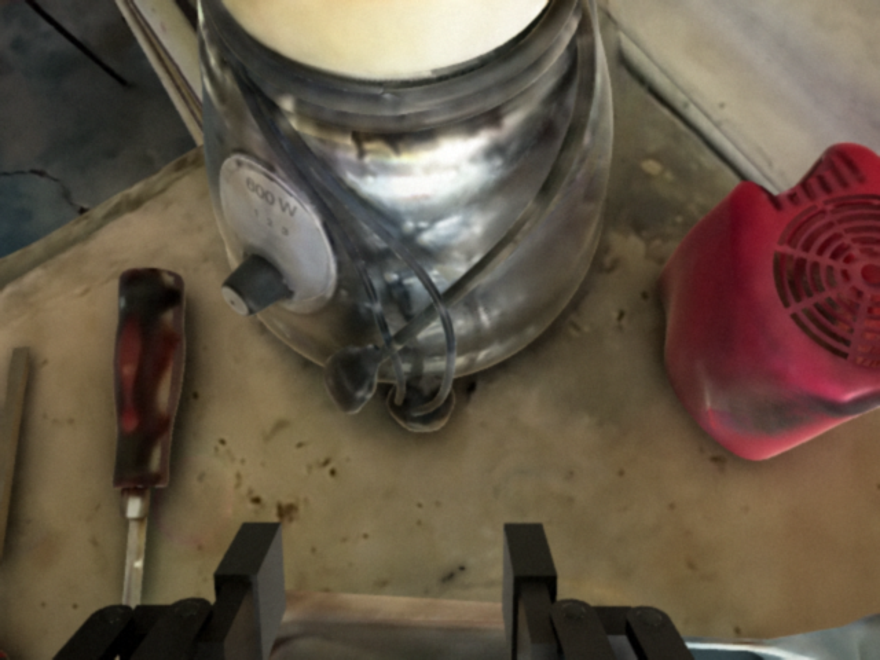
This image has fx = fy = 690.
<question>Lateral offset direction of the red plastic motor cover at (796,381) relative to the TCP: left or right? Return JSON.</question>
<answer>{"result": "right"}</answer>
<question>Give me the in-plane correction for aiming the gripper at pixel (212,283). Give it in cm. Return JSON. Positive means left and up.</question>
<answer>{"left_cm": 11.0, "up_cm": 1.6}</answer>
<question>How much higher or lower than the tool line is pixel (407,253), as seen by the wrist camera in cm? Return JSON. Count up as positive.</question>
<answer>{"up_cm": 4.6}</answer>
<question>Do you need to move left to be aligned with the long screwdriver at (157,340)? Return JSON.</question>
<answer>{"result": true}</answer>
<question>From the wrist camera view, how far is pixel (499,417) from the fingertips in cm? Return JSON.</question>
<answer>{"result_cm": 21.0}</answer>
